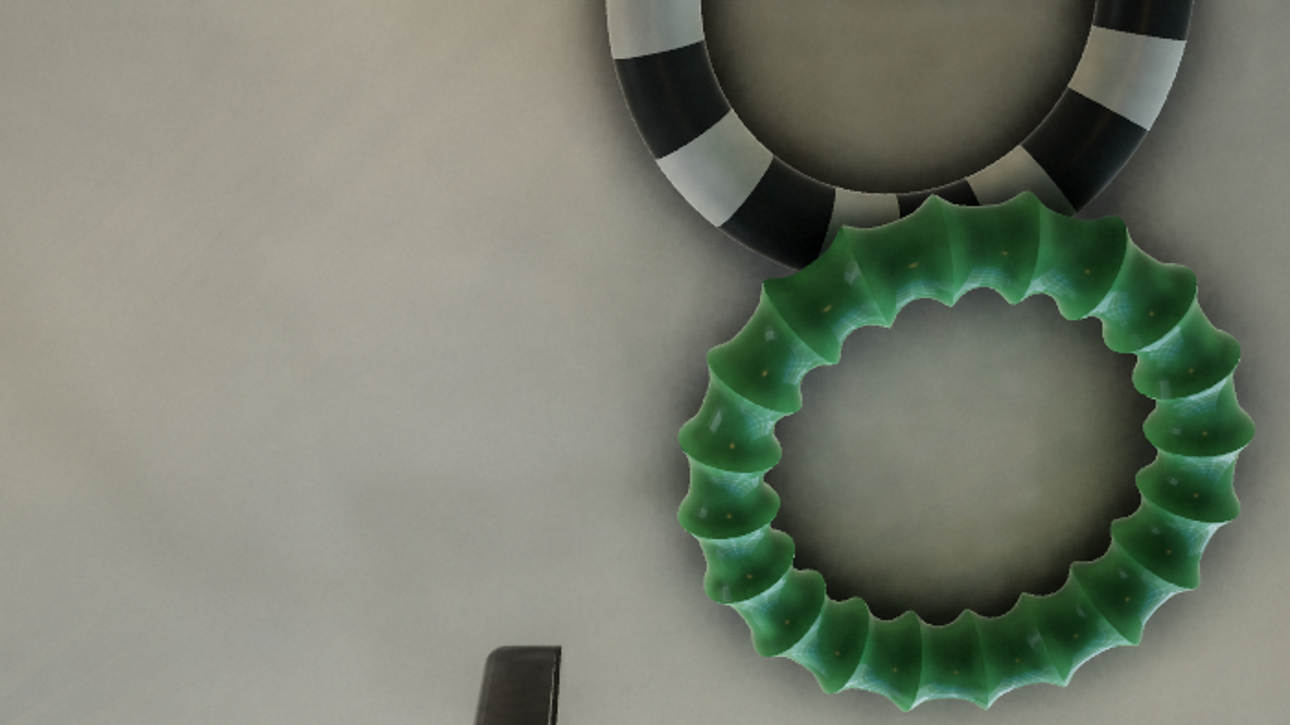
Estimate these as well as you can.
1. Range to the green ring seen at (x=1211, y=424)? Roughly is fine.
Close to 19 centimeters.
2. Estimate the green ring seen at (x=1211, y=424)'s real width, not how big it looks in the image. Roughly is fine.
That'd be about 6 centimeters.
